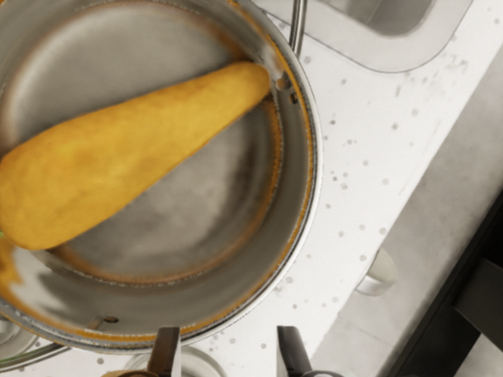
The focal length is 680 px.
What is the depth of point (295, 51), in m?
0.218
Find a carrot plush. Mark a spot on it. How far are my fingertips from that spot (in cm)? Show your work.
Where the fingertips would meet: at (227, 361), depth ≈ 20.3 cm
Carrot plush: at (54, 199), depth ≈ 23.2 cm
Ahead = object depth - fingertip depth = 23.2 - 20.3 = 2.9 cm
Right of the fingertips ≈ -5.9 cm
Down from the fingertips ≈ -4.9 cm
Distance = √(ahead² + right² + down²) = √(2.9² + (-5.9)² + (-4.9)²) = 8.2 cm
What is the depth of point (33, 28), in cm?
25.5
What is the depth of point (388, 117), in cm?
29.3
